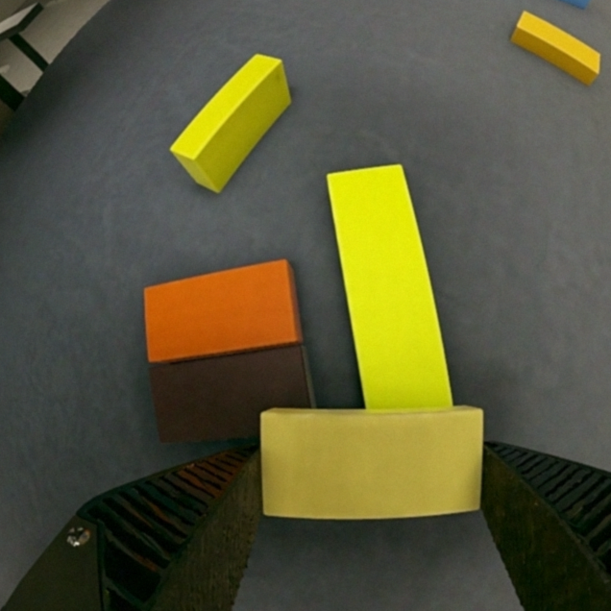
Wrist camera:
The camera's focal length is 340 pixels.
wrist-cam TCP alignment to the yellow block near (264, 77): Left by 0.040 m / up by 0.128 m
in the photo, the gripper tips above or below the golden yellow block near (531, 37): Below
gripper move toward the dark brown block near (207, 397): Left by 0.055 m / up by 0.009 m / forward by 0.014 m
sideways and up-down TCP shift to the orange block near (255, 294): Left by 0.038 m / up by 0.042 m
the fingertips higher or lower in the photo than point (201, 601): Higher
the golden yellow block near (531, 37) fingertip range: 0.232 m
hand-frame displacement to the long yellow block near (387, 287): Right by 0.006 m / up by 0.044 m / forward by 0.026 m
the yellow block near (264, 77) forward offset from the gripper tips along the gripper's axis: 0.041 m
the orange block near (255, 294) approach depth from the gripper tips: 0.026 m
